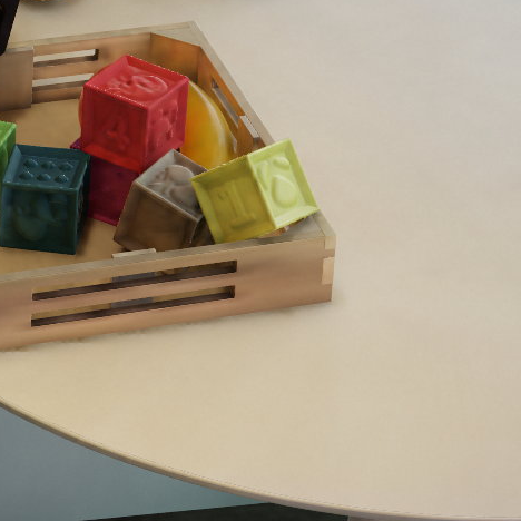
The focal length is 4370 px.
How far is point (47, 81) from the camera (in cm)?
321.9
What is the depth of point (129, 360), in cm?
290.7
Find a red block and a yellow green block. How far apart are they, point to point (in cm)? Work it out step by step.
Red block: at (133, 130), depth: about 299.6 cm
Yellow green block: at (259, 192), depth: about 293.3 cm
Difference in the image plane: about 9.5 cm
Depth difference = 299.6 - 293.3 = 6.3 cm
Straight-line distance = sqrt(difference in the image plane^2 + depth difference^2) = sqrt(9.5^2 + 6.3^2) = 11.4 cm
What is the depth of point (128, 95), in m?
2.995
